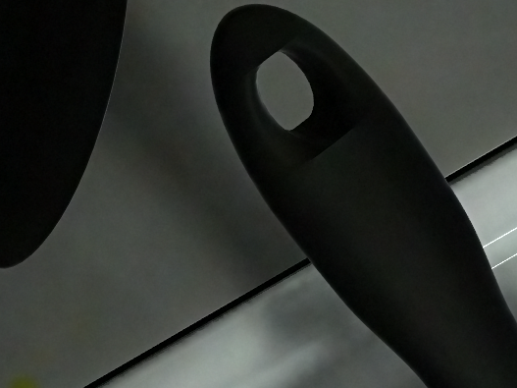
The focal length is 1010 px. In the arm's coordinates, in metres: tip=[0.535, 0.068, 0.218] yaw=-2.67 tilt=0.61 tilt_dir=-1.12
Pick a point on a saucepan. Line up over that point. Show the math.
Saucepan: pixel (479, 373)
Going straight down, the gripper lands at: (153, 283)
Offset right in the picture ≈ 0.069 m
Offset up in the picture ≈ -0.014 m
Picture right, in the arm's axes = (cos(yaw), sin(yaw)) = (cos(-2.67), sin(-2.67)) = (-0.891, -0.454)
Picture up, in the arm's axes = (-sin(yaw), cos(yaw)) = (0.454, -0.891)
Move = offset right · picture right + offset up · picture up = 0.069 · (-0.891, -0.454) + (-0.014) · (0.454, -0.891) = (-0.068, -0.019) m
Goal = tip + move = (0.535, 0.068) + (-0.068, -0.019) = (0.467, 0.049) m
Length of the move = √((-0.068)² + (-0.019)²) = 0.071 m
Lined up already (within 0.02 m)? 0.071 ≥ 0.02, so no
